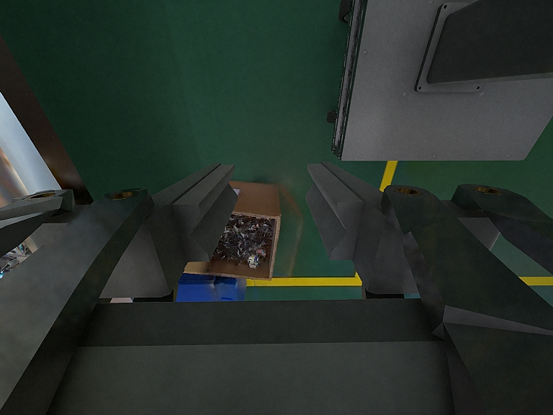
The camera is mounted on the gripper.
Depth check: is the spot at (550,46) in front of the spot at (477,125) from the camera's point of view? -> yes
Is the spot at (2,171) more distant from the camera than 70 centimeters? -> no
What's the z-distance of the spot at (240,287) from the camera (cm)? -> about 127.8 centimeters
I need to know: is the spot at (510,130) nearer the camera than the spot at (109,365) is? -> no
Based on this photo, what's the distance between the spot at (384,80) and the spot at (109,365) (cm)? -> about 69.2 centimeters
Let me know the depth of the spot at (384,80). [cm] -> about 52.0 centimeters
